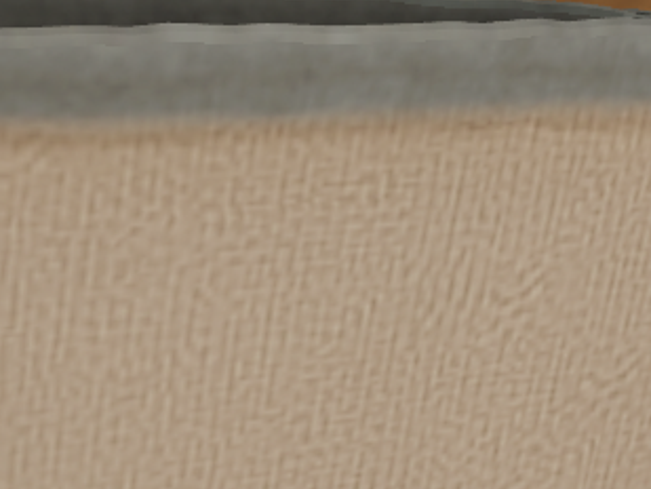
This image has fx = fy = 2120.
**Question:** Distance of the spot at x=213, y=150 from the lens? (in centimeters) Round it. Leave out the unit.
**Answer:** 24

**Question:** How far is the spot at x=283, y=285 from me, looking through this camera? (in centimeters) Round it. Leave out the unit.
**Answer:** 25

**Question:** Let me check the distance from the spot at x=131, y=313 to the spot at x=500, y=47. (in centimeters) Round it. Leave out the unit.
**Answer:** 5

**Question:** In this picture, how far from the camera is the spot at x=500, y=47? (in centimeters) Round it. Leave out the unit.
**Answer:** 25

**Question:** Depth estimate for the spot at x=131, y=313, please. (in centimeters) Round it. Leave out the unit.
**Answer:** 25

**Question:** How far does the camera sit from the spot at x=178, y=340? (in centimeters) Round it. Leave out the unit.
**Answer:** 25

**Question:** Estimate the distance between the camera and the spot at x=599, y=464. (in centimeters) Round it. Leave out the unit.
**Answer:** 29

